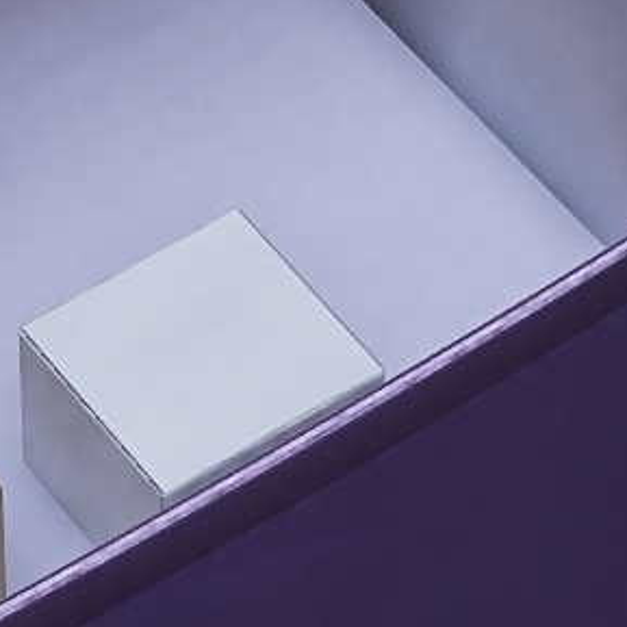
Prompt: What distance is the point at (428, 352) from the camera at? Round it.
Response: around 78 centimeters

Prompt: How far does the point at (300, 599) lie from the point of view of this shot? Round it.
Response: around 65 centimeters

Prompt: What depth would a depth sensor at the camera report for the point at (289, 131)? Round it.
Response: around 81 centimeters

